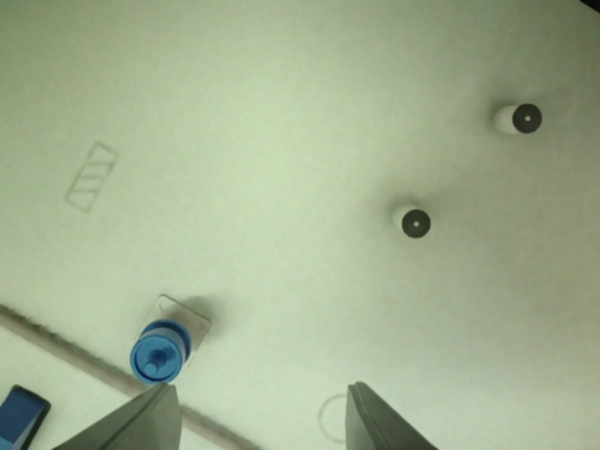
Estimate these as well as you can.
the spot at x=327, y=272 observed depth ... 8.4 inches.
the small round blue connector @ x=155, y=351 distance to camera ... 7.5 inches.
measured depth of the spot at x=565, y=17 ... 8.0 inches.
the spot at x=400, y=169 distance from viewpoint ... 8.2 inches.
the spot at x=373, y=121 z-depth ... 8.2 inches.
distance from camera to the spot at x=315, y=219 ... 8.3 inches.
